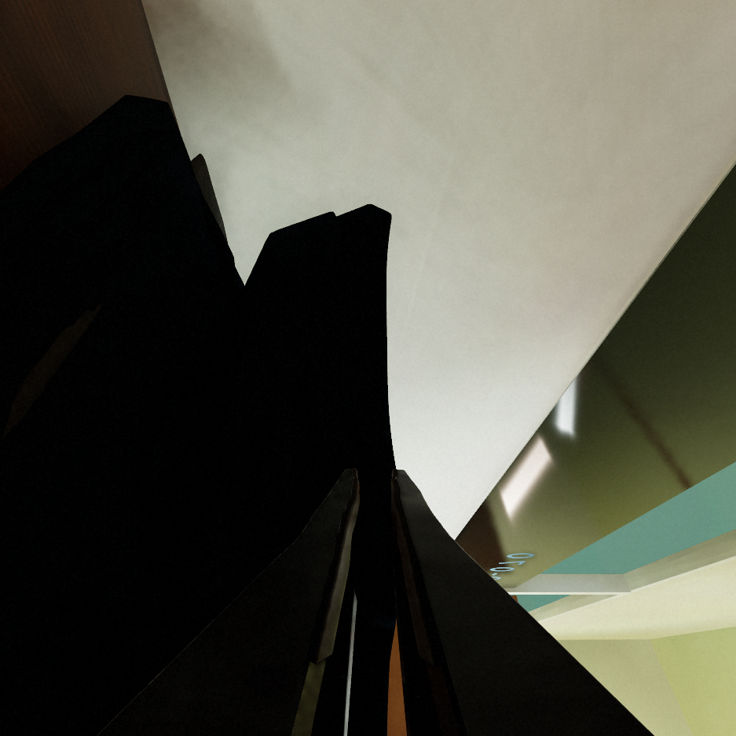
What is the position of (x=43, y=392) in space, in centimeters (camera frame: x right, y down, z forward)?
(-9.1, 0.7, 9.2)

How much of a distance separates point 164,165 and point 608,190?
0.27 m

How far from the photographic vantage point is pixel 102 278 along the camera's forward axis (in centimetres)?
11.0

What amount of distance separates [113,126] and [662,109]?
287mm

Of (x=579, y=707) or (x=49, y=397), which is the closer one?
(x=579, y=707)

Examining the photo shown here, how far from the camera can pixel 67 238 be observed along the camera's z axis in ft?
0.32

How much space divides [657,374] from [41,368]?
574 millimetres

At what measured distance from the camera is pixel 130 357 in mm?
128

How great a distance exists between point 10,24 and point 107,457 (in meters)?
0.14

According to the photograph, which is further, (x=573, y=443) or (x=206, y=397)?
(x=573, y=443)

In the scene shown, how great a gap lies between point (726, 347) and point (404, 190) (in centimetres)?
44.3

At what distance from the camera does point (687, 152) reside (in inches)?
8.69

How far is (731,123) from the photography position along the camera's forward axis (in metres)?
0.21

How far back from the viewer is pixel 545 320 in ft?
1.04

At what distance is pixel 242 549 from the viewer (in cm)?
10.4

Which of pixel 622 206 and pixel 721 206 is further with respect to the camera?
pixel 721 206

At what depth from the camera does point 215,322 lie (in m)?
0.20

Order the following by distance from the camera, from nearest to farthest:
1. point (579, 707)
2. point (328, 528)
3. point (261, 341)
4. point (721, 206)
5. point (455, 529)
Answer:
point (579, 707) → point (328, 528) → point (261, 341) → point (721, 206) → point (455, 529)

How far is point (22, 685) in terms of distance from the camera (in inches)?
3.51

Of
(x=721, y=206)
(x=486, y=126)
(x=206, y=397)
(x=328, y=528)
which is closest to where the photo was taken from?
(x=328, y=528)

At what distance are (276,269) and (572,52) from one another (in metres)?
0.20

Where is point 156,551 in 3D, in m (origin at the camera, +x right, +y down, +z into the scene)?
(-0.090, 0.078, 0.140)

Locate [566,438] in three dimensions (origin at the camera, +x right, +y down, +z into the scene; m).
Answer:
(0.319, 0.114, 0.543)
